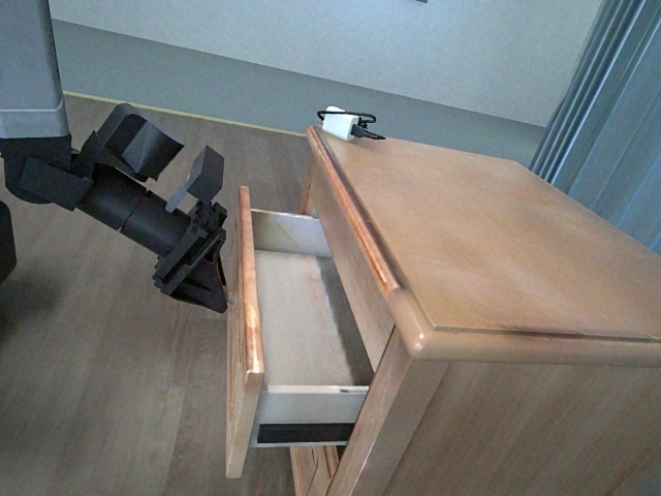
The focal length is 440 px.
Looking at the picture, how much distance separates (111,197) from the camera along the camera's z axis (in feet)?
1.444

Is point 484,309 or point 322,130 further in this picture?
point 322,130

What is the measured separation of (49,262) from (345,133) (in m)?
0.845

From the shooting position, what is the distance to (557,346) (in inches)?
13.03

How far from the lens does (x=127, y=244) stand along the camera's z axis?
1.204 meters

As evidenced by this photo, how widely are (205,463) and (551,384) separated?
1.892ft

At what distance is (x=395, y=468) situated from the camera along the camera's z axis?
403 millimetres

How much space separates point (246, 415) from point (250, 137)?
2.037 m

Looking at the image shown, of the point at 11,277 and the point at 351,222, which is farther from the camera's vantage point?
the point at 11,277

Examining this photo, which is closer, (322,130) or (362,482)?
(362,482)

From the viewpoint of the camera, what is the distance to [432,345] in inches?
11.82

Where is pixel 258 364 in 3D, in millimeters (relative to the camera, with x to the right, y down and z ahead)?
(-62, 100, 375)

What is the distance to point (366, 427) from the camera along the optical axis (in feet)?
1.294

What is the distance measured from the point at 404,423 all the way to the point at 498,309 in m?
0.124

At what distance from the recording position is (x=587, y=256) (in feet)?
1.592

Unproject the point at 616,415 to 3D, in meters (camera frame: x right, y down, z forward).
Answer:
(0.292, 0.171, 0.446)

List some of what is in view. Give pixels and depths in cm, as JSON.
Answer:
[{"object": "white charger", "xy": [338, 121], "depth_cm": 65.4}]

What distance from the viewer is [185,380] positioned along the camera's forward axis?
2.820ft
